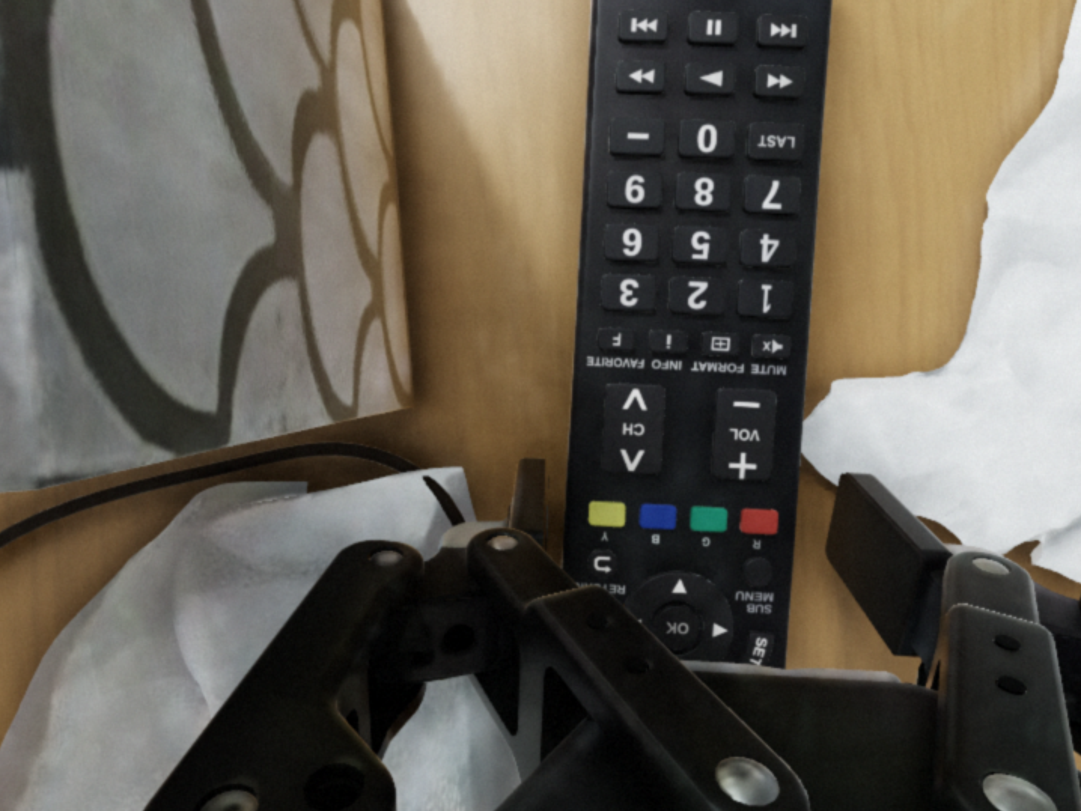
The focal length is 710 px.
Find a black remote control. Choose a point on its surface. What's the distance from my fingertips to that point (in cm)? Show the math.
Where the fingertips would meet: pixel (686, 493), depth ≈ 16.9 cm
Black remote control: pixel (739, 107), depth ≈ 14.6 cm
Forward = object depth − fingertip depth = 14.6 − 16.9 = -2.3 cm
Right of the fingertips ≈ 0.6 cm
Down from the fingertips ≈ -8.1 cm
Distance = √(forward² + right² + down²) = √((-2.3)² + 0.6² + (-8.1)²) = 8.4 cm
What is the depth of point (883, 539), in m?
0.137
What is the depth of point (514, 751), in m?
0.107
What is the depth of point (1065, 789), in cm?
6.8
